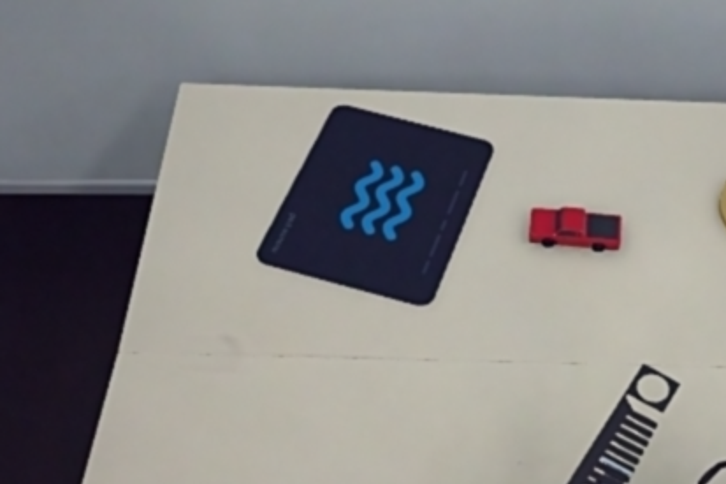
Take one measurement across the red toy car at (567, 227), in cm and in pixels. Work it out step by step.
Physical size: about 10.4 cm
Edge pixels: (530, 225), (620, 231)
Size in the image = sqrt((620 - 530)^2 + (231 - 225)^2) = 90 px
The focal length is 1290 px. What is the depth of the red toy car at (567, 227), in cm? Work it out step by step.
Depth = focal length * physical size / size in the image = 1290 * 10.4 / 90 = 149.1 cm
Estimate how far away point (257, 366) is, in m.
1.375
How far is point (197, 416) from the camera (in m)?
1.333
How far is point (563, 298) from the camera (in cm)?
146.0
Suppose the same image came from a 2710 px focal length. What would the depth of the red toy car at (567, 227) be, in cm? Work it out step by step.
Depth = focal length * physical size / size in the image = 2710 * 10.4 / 90 = 313.2 cm
